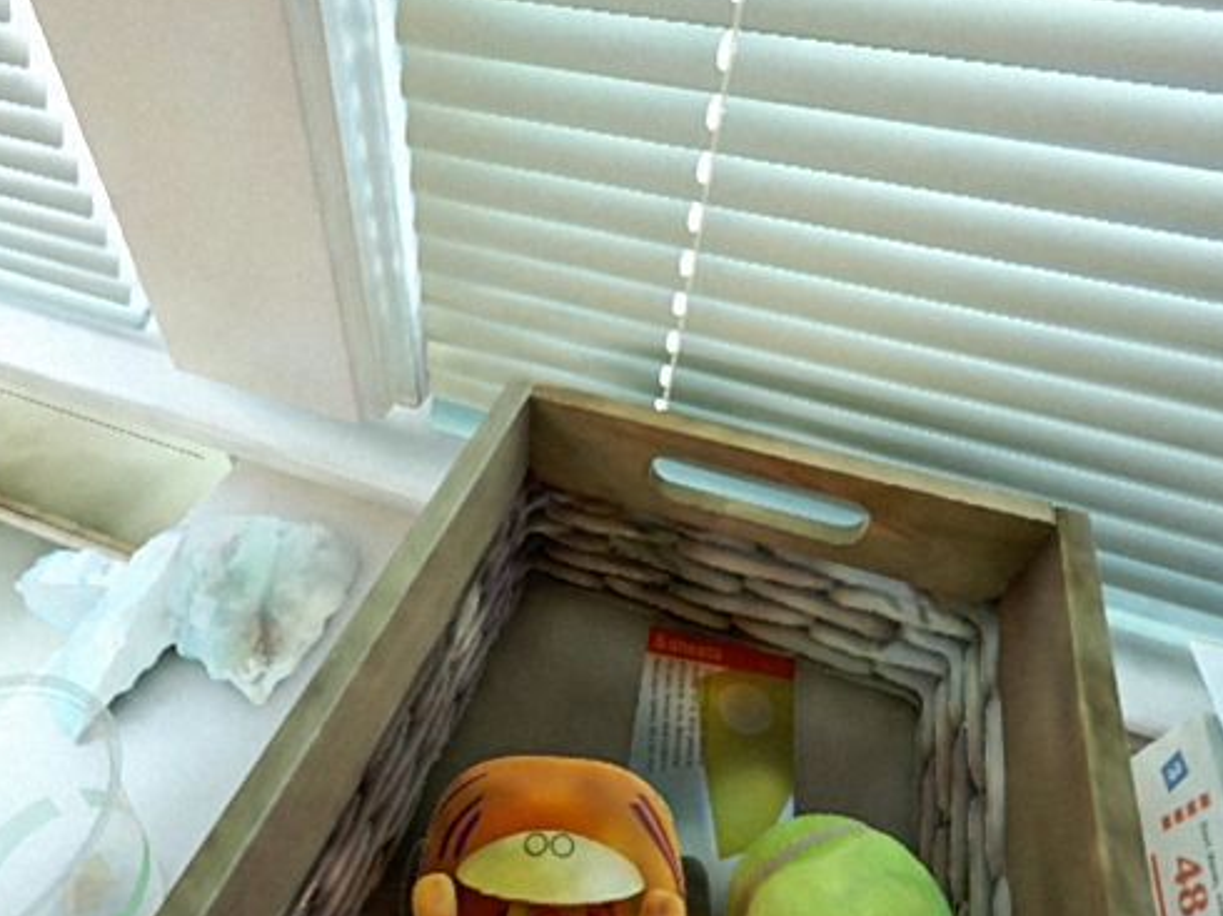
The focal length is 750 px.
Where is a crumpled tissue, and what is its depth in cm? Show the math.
Position in the image: (203, 592)
Edge pixels: (32, 612), (339, 607)
Size in pixels = √((339 - 32)² + (612 - 607)²) = 307 px
Actual size ≈ 16.5 cm
Distance = focal length × actual size / size in pixels = 750 × 16.5 / 307 = 40.3 cm
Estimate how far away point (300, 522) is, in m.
0.412
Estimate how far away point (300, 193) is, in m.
0.325
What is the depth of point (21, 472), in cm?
65.8
